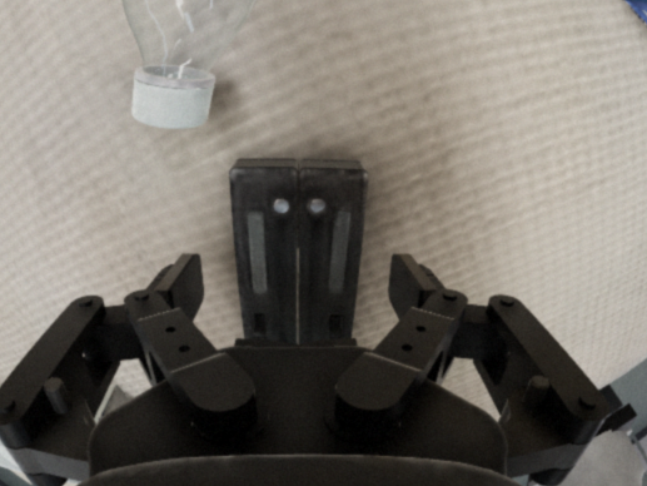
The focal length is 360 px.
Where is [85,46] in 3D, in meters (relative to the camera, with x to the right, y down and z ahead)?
(-0.115, -0.094, 0.127)

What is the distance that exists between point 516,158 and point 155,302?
180 mm

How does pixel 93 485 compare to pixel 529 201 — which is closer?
pixel 93 485

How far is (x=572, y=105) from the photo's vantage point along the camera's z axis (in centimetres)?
15.4

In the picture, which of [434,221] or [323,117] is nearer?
[323,117]

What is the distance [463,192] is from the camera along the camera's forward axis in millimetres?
177

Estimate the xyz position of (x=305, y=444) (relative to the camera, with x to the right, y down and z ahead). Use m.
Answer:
(-0.003, 0.036, 0.057)

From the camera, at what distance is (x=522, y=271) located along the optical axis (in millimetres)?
205

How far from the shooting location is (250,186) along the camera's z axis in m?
0.151

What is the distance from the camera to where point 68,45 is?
12.5cm

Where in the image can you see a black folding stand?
(279, 281)

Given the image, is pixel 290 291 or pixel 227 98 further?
pixel 290 291

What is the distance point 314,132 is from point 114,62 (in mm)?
104

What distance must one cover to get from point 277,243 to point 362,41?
100 millimetres

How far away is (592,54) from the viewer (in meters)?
0.139

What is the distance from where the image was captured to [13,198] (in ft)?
0.525

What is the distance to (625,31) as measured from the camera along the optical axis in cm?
13.0

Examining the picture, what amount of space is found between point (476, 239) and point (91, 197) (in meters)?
0.216
